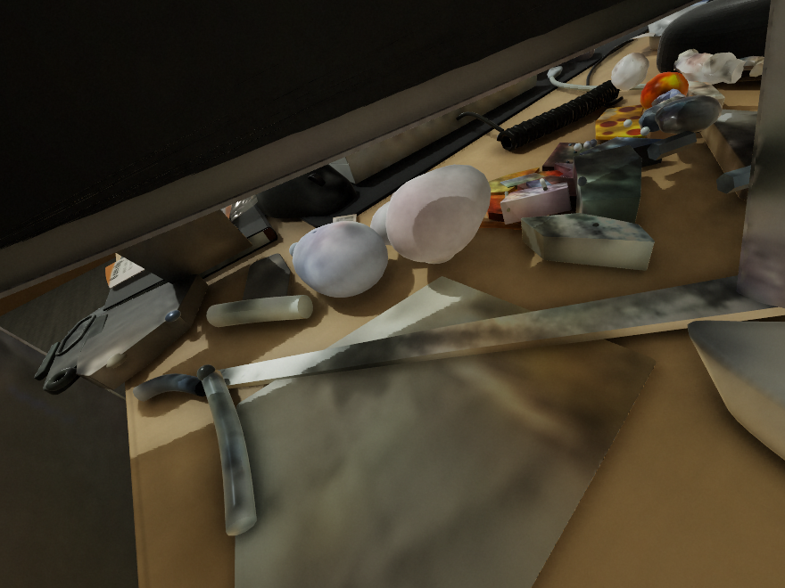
> For this image, determine the depth of the pale blue toy near x=351, y=269.
About 189 millimeters.
> How wide is the pale blue toy near x=351, y=269 where the fingers would close on it?
It measures about 57 millimeters.
> Judging by the image, how wide do you think the grey-green block near x=543, y=237 is?
Maybe 30 millimeters.
> How do the dark green block near x=613, y=187 and the grey-green sheet compare, which is closer to the camera?
The grey-green sheet is closer to the camera.
